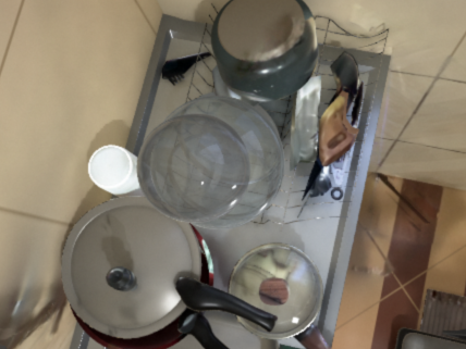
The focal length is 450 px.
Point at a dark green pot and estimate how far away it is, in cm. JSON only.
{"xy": [257, 60], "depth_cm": 79.3}
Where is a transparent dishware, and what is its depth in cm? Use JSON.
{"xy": [203, 164], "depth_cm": 68.7}
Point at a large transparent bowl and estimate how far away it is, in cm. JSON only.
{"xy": [262, 151], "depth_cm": 78.9}
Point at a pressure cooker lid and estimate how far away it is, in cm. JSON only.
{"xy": [126, 295], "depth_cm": 78.4}
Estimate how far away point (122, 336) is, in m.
0.791
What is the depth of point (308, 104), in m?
0.874
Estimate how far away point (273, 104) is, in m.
1.013
